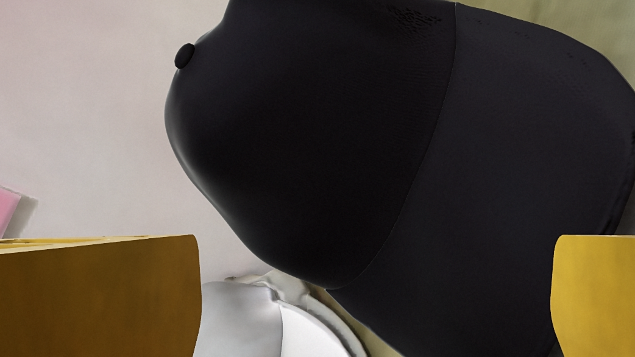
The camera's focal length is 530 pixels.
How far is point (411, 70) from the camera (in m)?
0.239
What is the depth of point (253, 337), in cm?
43.8
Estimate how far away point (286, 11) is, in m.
0.252
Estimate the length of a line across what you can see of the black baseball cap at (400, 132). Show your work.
Physical size ≈ 16.2 cm
Edge pixels: (318, 286), (469, 6)
Size in pixels = sqrt((469 - 318)^2 + (286 - 6)^2) = 318 px
